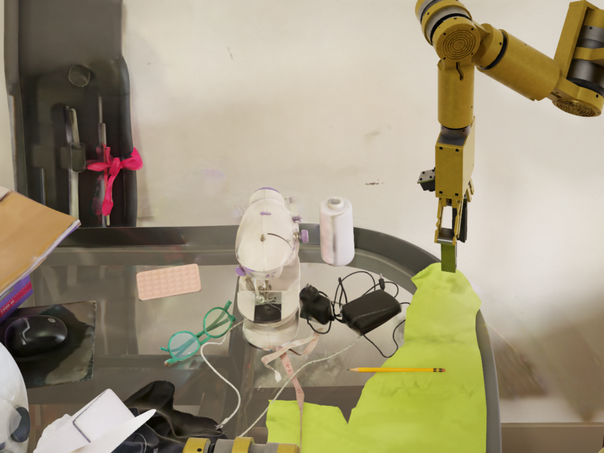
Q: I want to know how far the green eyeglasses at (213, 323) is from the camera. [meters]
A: 2.17 m
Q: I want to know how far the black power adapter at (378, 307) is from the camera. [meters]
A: 2.17 m
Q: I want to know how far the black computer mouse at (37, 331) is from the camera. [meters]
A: 2.17 m
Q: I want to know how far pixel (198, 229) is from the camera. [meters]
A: 2.39 m
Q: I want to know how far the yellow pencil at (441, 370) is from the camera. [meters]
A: 2.09 m
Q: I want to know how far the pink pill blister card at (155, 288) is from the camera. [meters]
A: 2.27 m
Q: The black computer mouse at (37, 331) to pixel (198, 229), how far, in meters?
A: 0.35 m
